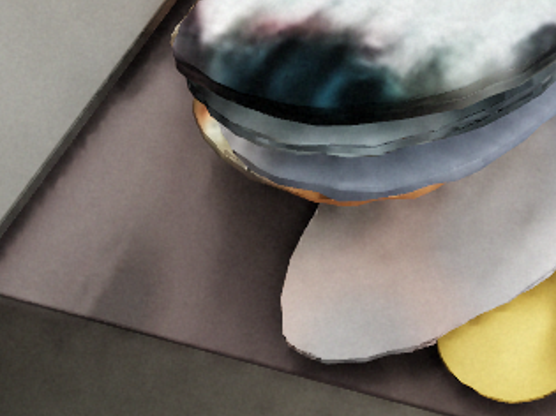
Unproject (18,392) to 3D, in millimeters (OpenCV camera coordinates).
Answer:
(-145, 103, 1038)

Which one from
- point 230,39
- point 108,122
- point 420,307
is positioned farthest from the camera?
point 108,122

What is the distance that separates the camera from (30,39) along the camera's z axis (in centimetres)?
84.7

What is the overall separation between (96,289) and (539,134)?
0.704 feet

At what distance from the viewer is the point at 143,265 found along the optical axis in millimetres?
854

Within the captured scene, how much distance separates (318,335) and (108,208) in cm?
12.3

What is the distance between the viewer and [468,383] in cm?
81.1

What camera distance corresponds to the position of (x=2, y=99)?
2.764 ft

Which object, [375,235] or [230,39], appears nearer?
[230,39]

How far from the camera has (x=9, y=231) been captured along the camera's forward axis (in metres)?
0.863

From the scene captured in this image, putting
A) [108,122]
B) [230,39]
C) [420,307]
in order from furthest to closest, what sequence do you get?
[108,122] > [420,307] > [230,39]

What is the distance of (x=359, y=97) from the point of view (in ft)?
2.393

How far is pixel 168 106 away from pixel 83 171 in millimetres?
51

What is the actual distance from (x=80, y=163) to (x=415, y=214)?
0.162 metres

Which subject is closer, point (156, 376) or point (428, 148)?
point (428, 148)

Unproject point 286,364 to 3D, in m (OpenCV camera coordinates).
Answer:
(0.004, 0.070, 0.834)

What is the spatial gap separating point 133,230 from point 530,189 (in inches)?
7.24

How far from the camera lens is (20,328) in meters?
0.899

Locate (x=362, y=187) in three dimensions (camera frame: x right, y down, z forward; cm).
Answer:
(3.6, -0.9, 78.1)

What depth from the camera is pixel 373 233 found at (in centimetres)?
82.9

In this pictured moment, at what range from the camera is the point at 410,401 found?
32.49 inches

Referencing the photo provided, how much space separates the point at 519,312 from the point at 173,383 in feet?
0.618
